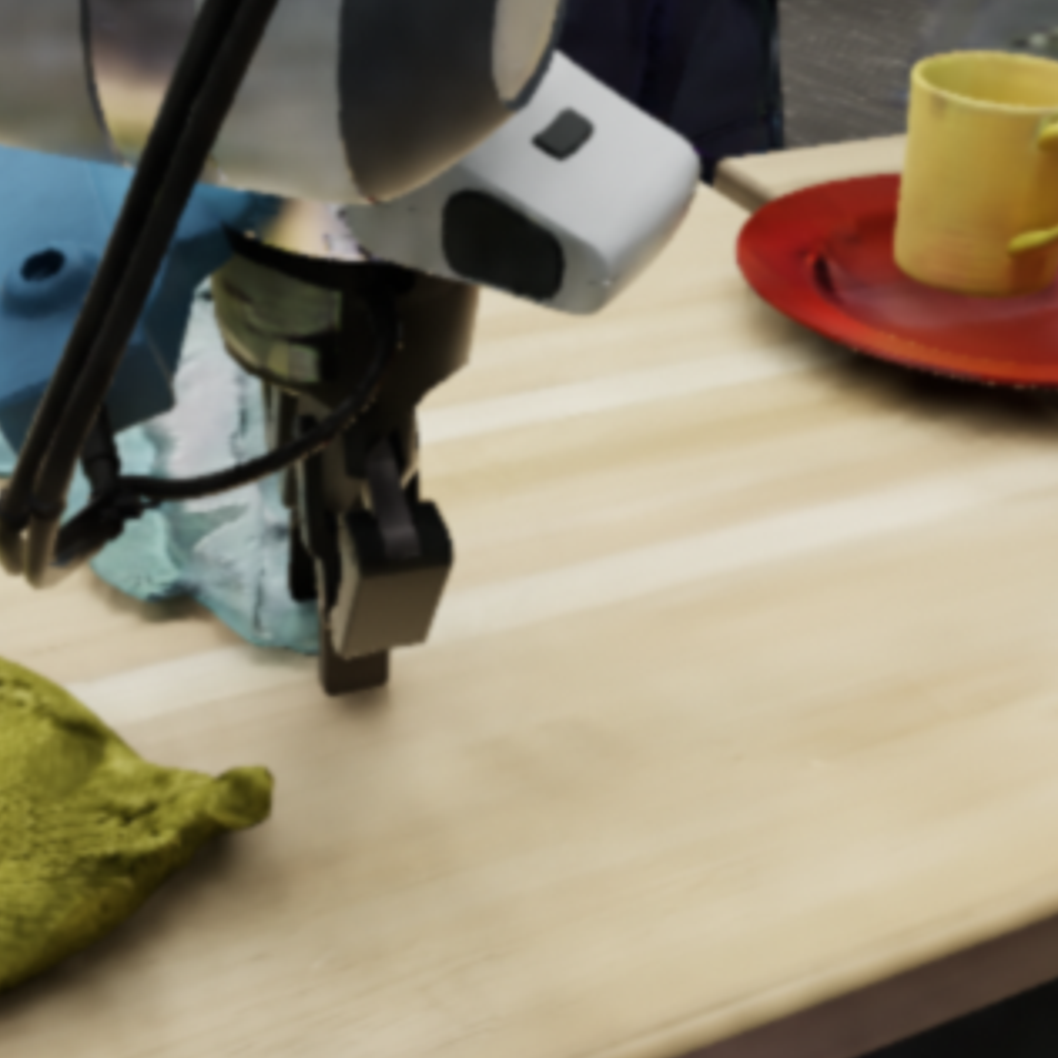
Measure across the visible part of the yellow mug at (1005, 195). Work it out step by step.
True size ~ 12.7 cm
Edges: (995, 297), (1021, 54)
Apparent size = sqrt((1021 - 995)**2 + (297 - 54)**2) = 244 px
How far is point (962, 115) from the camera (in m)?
0.78
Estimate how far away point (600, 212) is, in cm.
39.9
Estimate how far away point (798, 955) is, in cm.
45.4
